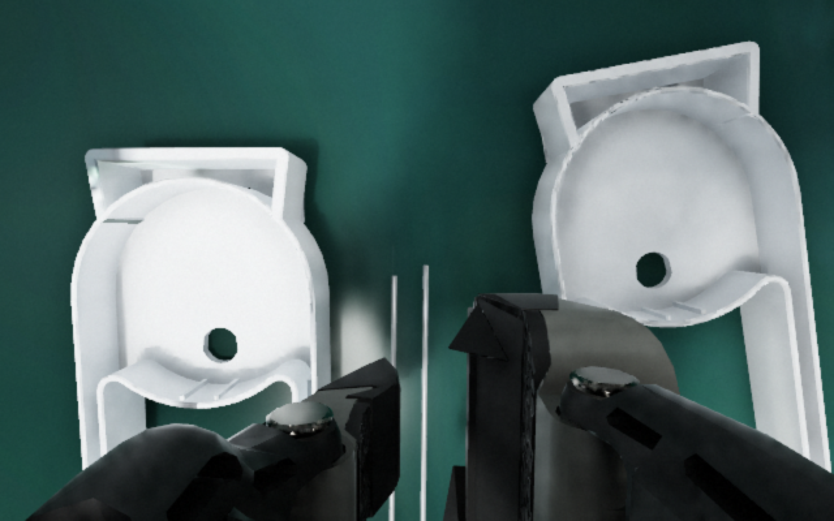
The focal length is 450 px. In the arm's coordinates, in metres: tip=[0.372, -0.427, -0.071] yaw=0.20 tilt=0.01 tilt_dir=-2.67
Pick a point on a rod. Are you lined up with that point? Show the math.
Rod: pixel (426, 284)
Where the gripper would land: (422, 374)
Offset right in the picture ≈ 0.002 m
Offset up in the picture ≈ 0.027 m
Picture right, in the arm's axes = (cos(yaw), sin(yaw)) = (cos(0.20), sin(0.20)) = (0.980, 0.199)
Picture up, in the arm's axes = (-sin(yaw), cos(yaw)) = (-0.199, 0.980)
Move = offset right * picture right + offset up * picture up = 0.002 * (0.980, 0.199) + 0.027 * (-0.199, 0.980) = (-0.003, 0.027) m
Goal = tip + move = (0.372, -0.427) + (-0.003, 0.027) = (0.369, -0.400) m
Distance to move = sqrt((-0.003)^2 + 0.027^2) = 0.027 m
Lined up (within 0.02 m)? 0.027 >= 0.02, so no
